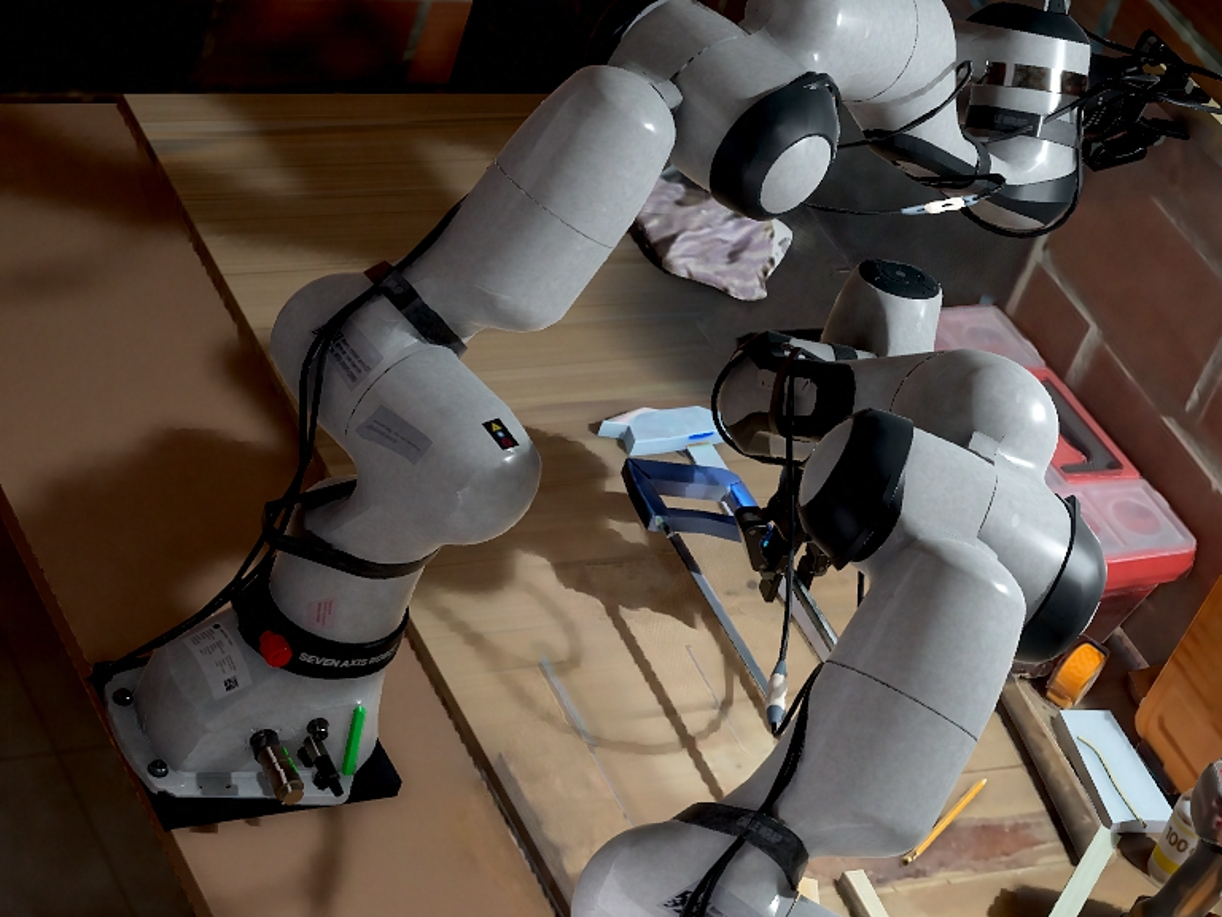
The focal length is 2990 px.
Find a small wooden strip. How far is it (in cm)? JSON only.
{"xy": [863, 901], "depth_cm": 246.6}
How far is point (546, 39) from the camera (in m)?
3.86
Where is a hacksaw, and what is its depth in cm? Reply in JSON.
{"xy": [694, 478], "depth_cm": 271.0}
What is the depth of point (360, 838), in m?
2.38
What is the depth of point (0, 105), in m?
3.02
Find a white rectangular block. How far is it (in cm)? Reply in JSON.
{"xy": [1151, 799], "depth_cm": 268.8}
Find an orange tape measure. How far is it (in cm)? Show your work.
Position in the image: (1081, 671)
Endpoints: (1054, 704), (1096, 641)
Span in pixels = sqrt((1096 - 1054)**2 + (704 - 641)**2) = 76 px
Real span ~ 7.0 cm
Depth = focal length * real span / span in pixels = 2990 * 7.0 / 76 = 275.4 cm
